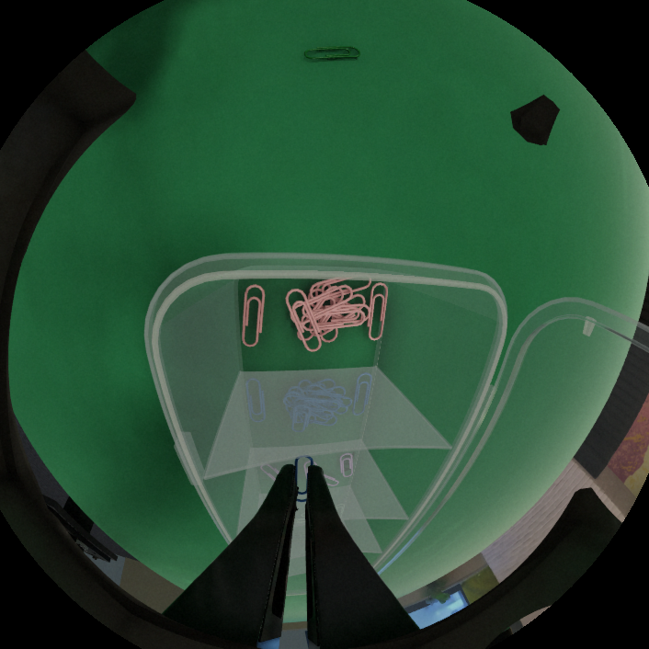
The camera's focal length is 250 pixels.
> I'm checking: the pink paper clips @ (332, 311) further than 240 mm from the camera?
No
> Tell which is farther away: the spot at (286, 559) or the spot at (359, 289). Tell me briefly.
The spot at (359, 289) is more distant.
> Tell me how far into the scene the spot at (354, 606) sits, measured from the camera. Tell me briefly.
Maybe 26 mm.
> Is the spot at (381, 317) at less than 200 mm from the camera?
Yes
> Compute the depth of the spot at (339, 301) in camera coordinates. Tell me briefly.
It's roughly 106 mm from the lens.
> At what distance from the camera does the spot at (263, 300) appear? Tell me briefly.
Around 101 mm.
